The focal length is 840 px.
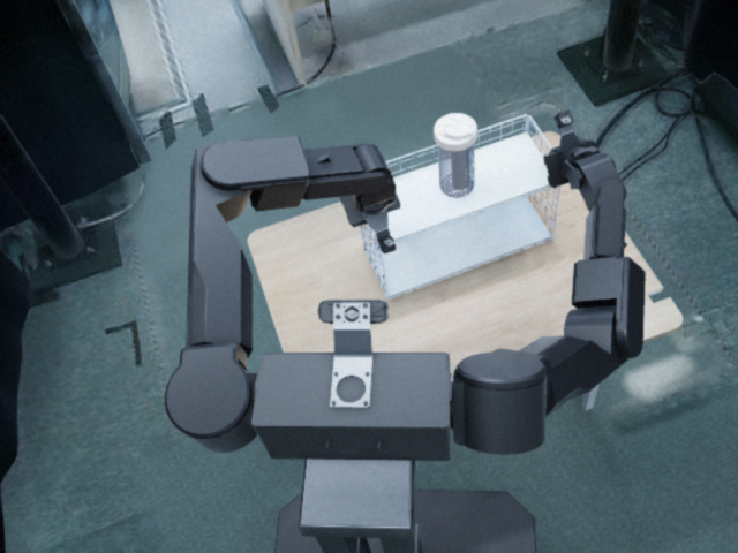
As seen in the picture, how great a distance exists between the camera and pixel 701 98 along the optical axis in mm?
2806

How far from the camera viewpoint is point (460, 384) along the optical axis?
43.72 inches

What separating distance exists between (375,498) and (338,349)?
211 millimetres

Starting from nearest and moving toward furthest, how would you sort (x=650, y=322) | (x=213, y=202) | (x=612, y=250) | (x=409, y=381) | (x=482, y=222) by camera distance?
(x=409, y=381) < (x=213, y=202) < (x=612, y=250) < (x=650, y=322) < (x=482, y=222)

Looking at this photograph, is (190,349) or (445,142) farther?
(445,142)

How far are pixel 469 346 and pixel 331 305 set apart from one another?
0.667m

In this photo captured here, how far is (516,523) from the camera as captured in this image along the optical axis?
6.366 feet

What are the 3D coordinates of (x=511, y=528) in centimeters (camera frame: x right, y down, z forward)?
(33.0, 58.3, 193.6)

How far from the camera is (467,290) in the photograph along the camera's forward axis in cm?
181.9

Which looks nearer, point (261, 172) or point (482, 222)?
point (261, 172)

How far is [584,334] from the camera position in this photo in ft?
4.579

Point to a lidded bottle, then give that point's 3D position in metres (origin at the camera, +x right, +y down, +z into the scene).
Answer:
(461, 139), at (0.173, -0.255, 1.559)

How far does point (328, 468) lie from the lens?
1.180 meters

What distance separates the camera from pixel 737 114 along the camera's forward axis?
107.15 inches

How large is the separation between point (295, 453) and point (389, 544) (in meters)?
0.199

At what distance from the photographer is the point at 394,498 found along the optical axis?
45.13 inches

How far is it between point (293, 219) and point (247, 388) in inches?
35.09

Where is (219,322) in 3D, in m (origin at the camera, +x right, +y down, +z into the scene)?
(-0.214, 0.065, 1.199)
